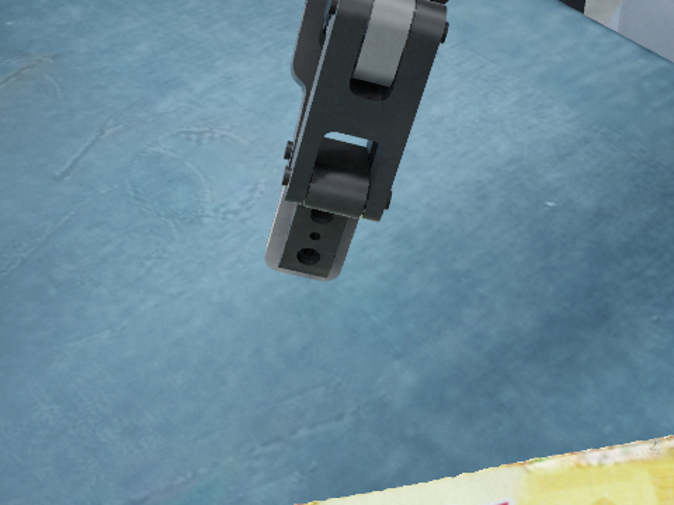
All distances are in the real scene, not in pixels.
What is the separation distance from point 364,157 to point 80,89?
33.1 centimetres

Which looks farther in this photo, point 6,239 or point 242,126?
point 242,126

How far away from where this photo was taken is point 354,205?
0.30 m

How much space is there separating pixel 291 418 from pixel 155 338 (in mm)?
69

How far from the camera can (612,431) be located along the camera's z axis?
0.45 metres

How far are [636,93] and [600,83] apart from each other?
19 mm

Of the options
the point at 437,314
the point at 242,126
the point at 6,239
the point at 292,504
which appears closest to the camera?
the point at 292,504

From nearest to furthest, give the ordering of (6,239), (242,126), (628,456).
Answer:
1. (628,456)
2. (6,239)
3. (242,126)

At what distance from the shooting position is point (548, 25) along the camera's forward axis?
640 millimetres

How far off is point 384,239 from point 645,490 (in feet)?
0.64

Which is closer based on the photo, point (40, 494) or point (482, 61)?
point (40, 494)

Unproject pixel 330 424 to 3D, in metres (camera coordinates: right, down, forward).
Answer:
(-0.002, 0.064, 0.454)

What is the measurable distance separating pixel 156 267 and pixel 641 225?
20.8 cm

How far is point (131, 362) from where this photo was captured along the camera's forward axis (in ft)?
1.57

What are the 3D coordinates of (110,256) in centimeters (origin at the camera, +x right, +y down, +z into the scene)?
(-9.6, 0.1, 52.3)

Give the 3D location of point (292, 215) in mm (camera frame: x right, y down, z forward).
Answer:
(-12, -10, 333)

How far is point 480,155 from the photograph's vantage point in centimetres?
56.5

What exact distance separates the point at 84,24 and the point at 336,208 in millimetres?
391

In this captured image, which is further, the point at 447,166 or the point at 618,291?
the point at 447,166

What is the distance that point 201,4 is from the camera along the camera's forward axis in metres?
0.66

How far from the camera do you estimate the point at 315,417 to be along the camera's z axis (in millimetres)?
457

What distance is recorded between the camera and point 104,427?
45.7 centimetres

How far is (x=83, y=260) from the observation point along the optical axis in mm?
522
